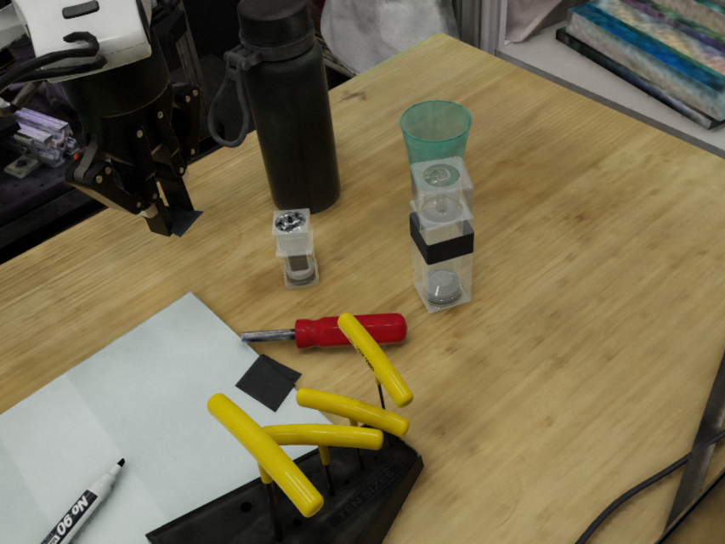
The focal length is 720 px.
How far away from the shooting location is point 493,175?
0.836 metres

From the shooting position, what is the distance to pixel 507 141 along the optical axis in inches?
34.58

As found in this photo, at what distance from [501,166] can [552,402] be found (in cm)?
32.9

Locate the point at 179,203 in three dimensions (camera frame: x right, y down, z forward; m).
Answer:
(-0.155, -0.058, 0.610)

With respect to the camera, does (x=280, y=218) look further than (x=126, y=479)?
Yes

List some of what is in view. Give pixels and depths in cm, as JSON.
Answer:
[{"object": "book", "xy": [708, 93], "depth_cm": 92.3}, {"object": "black water bottle", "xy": [300, 160], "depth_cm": 75.6}, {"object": "yellow hex key", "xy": [372, 436], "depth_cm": 46.6}]

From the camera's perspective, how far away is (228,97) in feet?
7.921

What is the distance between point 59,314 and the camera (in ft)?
2.427

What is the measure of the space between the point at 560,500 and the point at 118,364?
41.4 centimetres

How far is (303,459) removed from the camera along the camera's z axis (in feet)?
1.856

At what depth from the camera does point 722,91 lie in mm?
908

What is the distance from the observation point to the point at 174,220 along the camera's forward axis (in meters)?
0.601

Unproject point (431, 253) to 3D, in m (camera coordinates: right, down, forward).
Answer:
(0.061, -0.016, 0.637)

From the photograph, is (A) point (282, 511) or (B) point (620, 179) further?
(B) point (620, 179)

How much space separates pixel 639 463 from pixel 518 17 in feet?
2.579

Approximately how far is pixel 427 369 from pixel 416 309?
0.072m

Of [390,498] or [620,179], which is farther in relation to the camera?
[620,179]

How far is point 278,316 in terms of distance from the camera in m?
0.712
